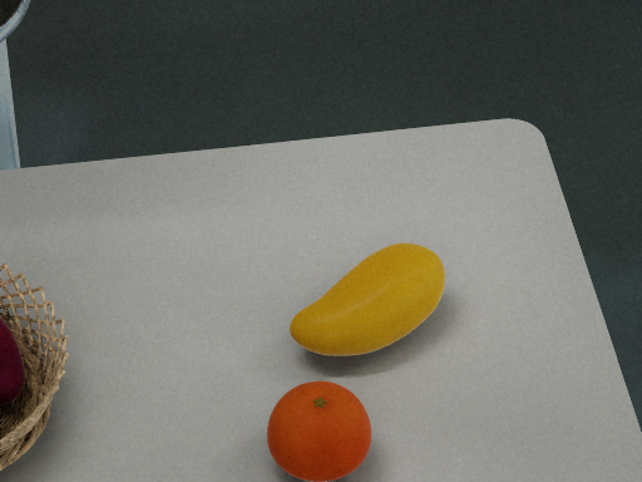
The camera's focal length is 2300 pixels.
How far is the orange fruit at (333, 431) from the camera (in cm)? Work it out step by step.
True size ≈ 7.5 cm
Edge pixels: (267, 431), (370, 431)
Apparent size = 370 − 267 = 103 px
Depth = focal length × true size ÷ apparent size = 2300 × 7.5 ÷ 103 = 167.5 cm
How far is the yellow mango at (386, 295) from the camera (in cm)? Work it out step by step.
True size ≈ 12.3 cm
Edge pixels: (317, 352), (437, 254)
Apparent size = √((437 − 317)² + (352 − 254)²) = 155 px
Depth = focal length × true size ÷ apparent size = 2300 × 12.3 ÷ 155 = 182.5 cm
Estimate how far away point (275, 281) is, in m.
1.84
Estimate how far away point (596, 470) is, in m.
1.70
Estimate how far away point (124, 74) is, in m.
3.17
